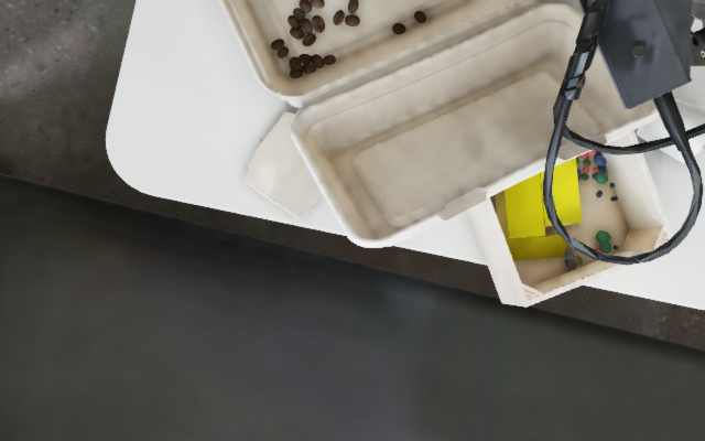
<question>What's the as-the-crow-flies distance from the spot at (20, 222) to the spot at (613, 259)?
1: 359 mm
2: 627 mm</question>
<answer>2</answer>
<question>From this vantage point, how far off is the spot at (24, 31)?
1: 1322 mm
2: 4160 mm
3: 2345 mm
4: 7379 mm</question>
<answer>1</answer>
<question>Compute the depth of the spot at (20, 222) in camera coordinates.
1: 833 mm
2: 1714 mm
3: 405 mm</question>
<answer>1</answer>
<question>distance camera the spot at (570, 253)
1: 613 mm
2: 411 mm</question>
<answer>1</answer>
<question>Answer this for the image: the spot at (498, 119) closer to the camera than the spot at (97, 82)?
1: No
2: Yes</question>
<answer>2</answer>
